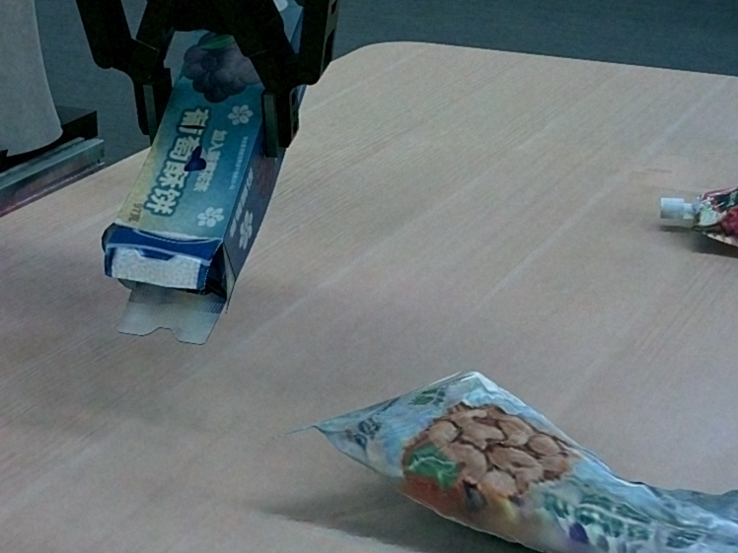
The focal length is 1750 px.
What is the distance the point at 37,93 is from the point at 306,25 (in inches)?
18.93

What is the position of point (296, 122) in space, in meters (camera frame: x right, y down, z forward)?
(-0.037, -0.079, 0.896)

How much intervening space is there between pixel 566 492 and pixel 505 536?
3.5 centimetres

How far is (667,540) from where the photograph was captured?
27.38 inches

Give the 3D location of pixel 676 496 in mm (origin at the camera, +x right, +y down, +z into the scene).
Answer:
(129, 93, 733)

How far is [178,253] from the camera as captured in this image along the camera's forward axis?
0.829 m

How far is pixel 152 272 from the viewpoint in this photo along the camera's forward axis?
2.710 feet

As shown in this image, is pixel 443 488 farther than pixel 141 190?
No

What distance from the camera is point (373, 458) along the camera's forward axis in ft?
2.484

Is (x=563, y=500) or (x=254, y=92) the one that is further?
(x=254, y=92)

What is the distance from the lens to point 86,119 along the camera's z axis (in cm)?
134.9

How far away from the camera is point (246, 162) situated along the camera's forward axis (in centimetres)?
86.9

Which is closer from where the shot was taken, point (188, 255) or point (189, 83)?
point (188, 255)

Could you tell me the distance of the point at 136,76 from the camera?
34.91 inches

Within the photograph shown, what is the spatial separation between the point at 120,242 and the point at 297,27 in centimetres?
16.7

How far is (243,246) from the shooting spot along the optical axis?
2.894 ft

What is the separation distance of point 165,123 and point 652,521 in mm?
338
